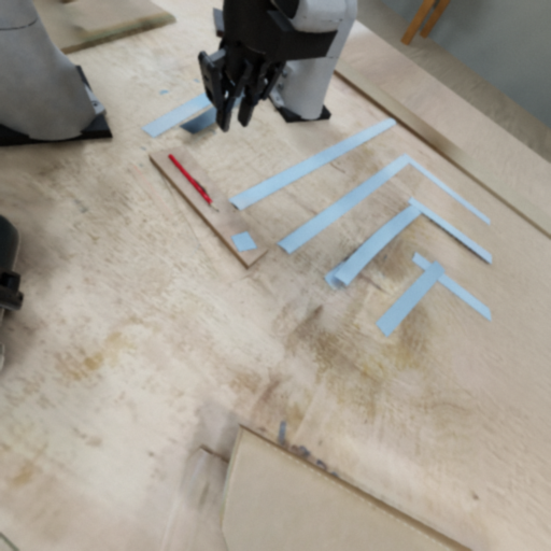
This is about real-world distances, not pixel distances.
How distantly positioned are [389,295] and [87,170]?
0.648m

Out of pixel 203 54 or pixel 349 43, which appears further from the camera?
pixel 349 43

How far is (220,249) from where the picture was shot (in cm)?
41.9

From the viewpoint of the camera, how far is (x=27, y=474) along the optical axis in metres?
0.242

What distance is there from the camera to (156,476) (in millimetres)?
270

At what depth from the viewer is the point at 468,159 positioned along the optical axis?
863 mm

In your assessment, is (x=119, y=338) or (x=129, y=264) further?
(x=129, y=264)

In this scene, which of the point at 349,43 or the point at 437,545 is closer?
the point at 437,545

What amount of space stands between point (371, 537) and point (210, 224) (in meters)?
0.486

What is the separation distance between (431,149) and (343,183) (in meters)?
0.518

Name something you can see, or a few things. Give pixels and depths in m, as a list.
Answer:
- long blue strip (318, 223): 0.510 m
- short light-blue strip (433, 269): 0.558 m
- long light-blue strip (382, 239): 0.549 m
- wooden board (223, 225): 0.421 m
- dark grey strip (206, 122): 0.519 m

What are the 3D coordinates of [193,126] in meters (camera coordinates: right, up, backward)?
(-0.183, 0.332, -0.492)

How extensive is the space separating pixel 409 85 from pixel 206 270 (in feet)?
4.374

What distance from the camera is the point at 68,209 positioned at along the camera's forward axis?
0.369 metres

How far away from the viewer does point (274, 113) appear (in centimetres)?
64.6

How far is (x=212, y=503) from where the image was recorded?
0.275 metres

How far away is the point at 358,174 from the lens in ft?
2.102

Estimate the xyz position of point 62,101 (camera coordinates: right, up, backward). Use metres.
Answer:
(-0.361, 0.295, -0.376)
